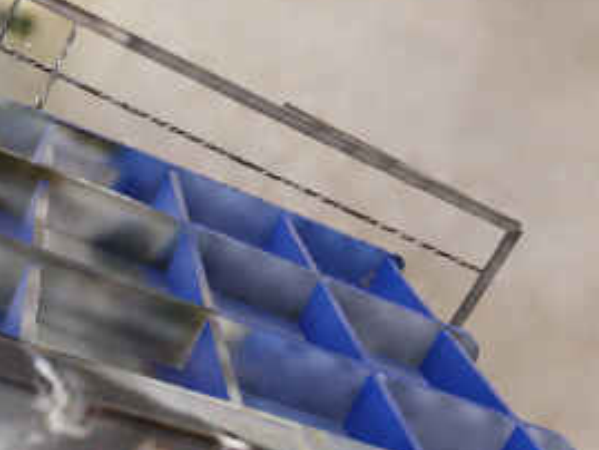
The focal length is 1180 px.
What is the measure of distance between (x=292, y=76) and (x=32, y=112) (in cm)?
34.3

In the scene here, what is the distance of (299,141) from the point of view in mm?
890

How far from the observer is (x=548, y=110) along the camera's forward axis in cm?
90.8

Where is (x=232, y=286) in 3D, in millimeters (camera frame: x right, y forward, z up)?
(-28, 488, -25)

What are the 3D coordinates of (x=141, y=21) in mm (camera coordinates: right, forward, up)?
(-110, 842, 142)

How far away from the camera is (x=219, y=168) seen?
88.9 cm

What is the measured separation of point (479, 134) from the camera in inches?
35.74

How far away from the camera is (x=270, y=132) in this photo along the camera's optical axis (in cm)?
88.5

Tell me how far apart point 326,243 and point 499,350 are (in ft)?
1.393

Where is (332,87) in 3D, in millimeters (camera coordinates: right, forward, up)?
(25, 878, 100)

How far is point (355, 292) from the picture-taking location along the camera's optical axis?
496 millimetres

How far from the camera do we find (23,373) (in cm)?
29.0

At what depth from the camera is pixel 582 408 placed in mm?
1016

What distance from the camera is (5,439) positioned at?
0.289m
